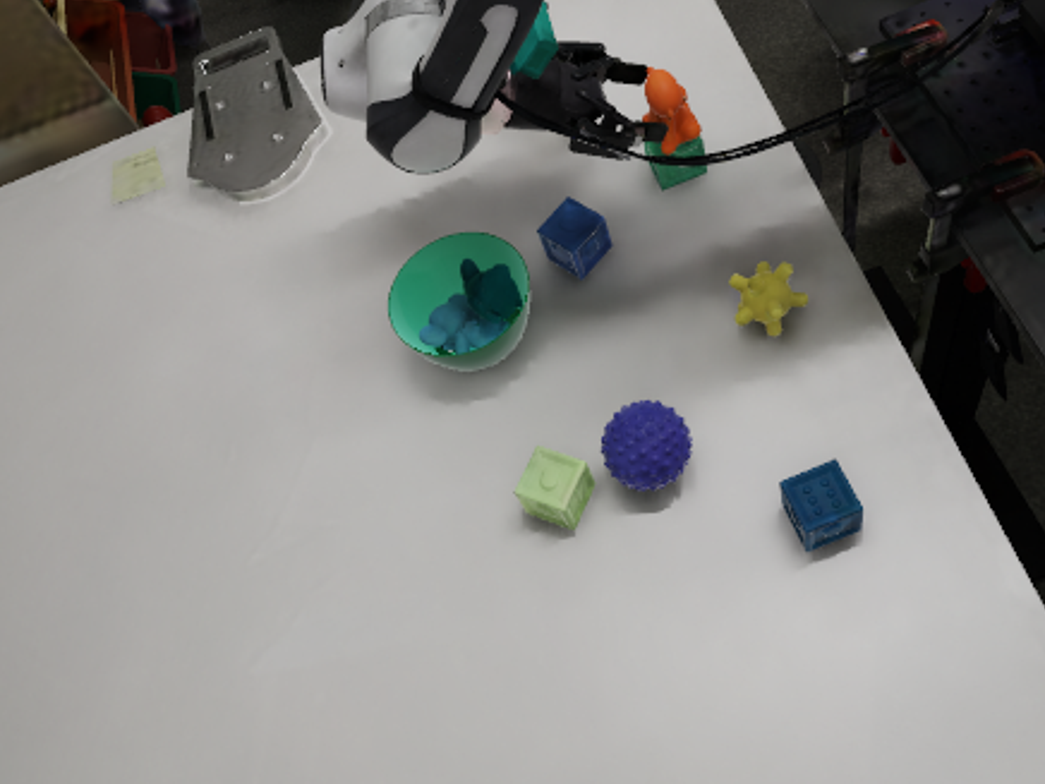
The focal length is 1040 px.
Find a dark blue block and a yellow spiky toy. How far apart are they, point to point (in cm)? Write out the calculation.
Dark blue block: pixel (825, 519), depth ≈ 90.2 cm
Yellow spiky toy: pixel (760, 291), depth ≈ 101.0 cm
Gap in the image plane ≈ 21.4 cm
Depth gap = 101.0 - 90.2 = 10.8 cm
Total distance = √(gap in the image plane² + depth gap²) = √(21.4² + 10.8²) = 24.0 cm
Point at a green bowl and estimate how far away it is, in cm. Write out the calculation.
Location: (413, 284)
Opposite edges: (388, 302), (529, 302)
Size in pixels = 529 - 388 = 141 px
Real size ≈ 14.9 cm
Distance = focal length × real size / size in pixels = 1040 × 14.9 / 141 = 109.9 cm
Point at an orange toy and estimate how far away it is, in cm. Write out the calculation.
Location: (686, 125)
Opposite edges: (647, 77), (685, 141)
Size in pixels = √((685 - 647)² + (141 - 77)²) = 74 px
Real size ≈ 8.2 cm
Distance = focal length × real size / size in pixels = 1040 × 8.2 / 74 = 115.2 cm
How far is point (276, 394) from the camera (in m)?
1.175
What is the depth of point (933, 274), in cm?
99.3
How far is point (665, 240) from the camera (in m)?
1.135
